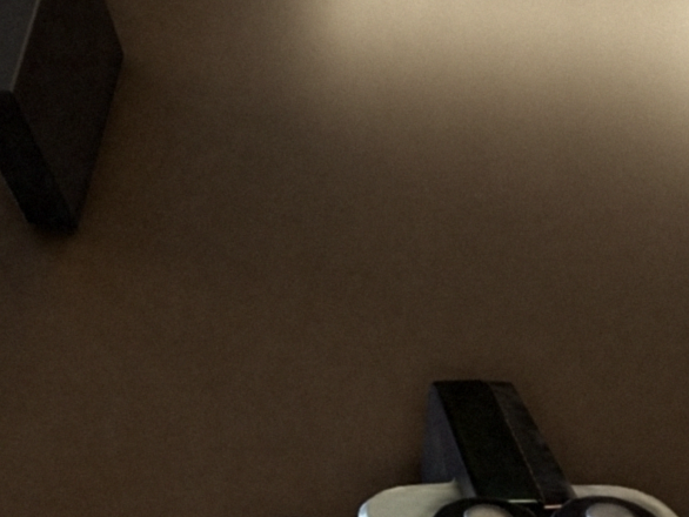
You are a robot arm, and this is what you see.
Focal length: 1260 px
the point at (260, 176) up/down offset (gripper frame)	Up 2.9 cm.
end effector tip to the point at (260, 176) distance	5.5 cm.
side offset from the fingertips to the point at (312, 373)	Left 2.0 cm.
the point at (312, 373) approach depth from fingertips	1.3 cm.
